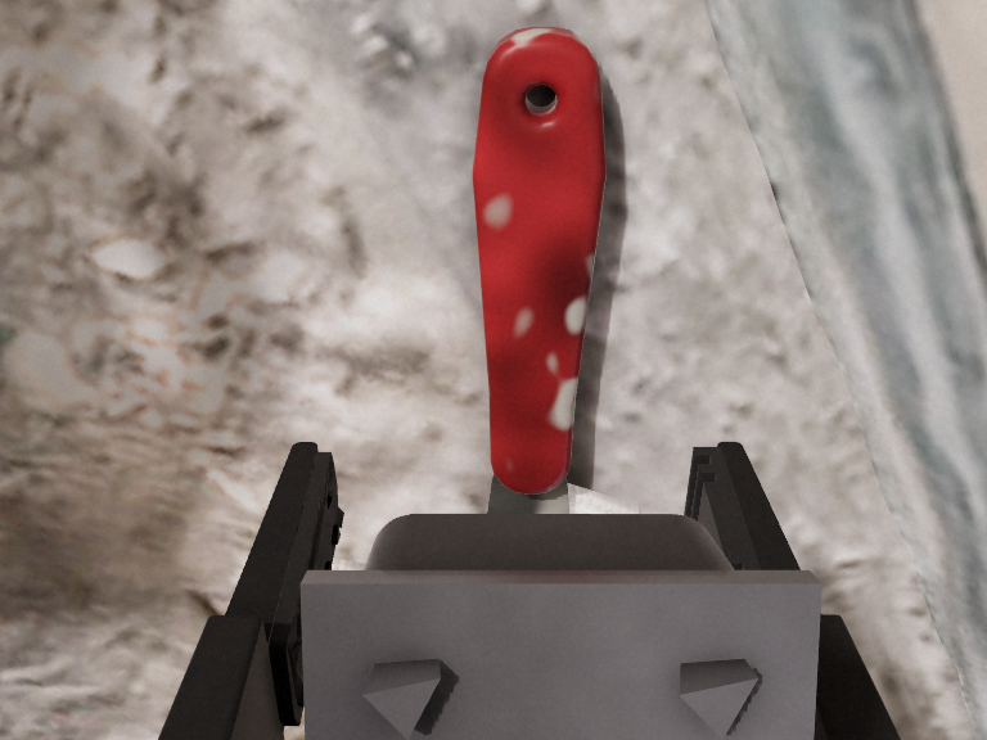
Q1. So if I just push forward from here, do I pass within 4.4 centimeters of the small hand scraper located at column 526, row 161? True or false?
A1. true

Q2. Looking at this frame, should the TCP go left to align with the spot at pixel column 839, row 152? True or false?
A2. false

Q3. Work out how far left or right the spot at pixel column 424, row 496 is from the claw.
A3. left by 2.1 centimeters

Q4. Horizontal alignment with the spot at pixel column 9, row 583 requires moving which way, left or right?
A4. left

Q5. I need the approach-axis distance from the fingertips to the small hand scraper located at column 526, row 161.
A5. approx. 6.3 centimeters

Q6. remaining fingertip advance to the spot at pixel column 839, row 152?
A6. approx. 6.4 centimeters

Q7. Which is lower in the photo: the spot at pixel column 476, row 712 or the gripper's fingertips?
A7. the spot at pixel column 476, row 712

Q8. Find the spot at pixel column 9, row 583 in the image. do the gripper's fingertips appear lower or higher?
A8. higher

